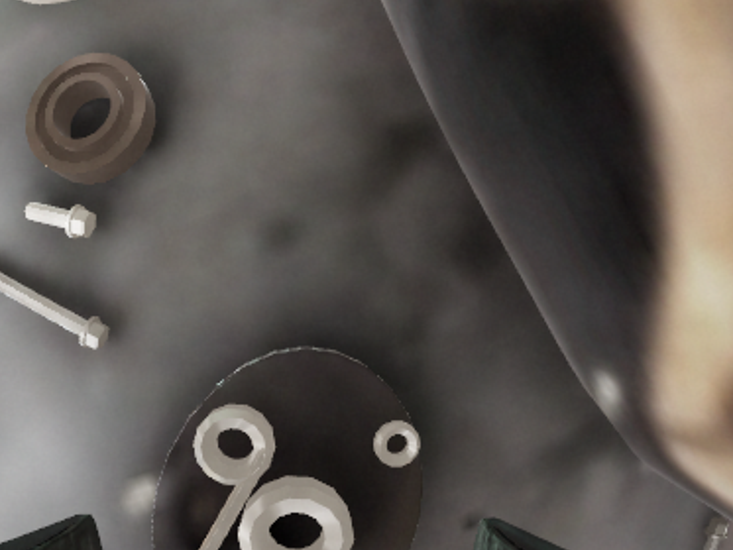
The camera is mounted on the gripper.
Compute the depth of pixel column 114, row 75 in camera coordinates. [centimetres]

Roughly 9.6 centimetres from the viewpoint.

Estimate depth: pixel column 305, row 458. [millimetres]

Somewhere near 93 millimetres.

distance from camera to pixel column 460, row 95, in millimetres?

Depth: 77 millimetres.

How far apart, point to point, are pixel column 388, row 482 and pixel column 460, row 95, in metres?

That's roughly 0.073 metres.

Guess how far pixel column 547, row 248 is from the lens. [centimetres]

Pixel column 547, row 248 sits about 7.6 centimetres away.

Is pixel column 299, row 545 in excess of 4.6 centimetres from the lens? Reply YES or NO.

YES

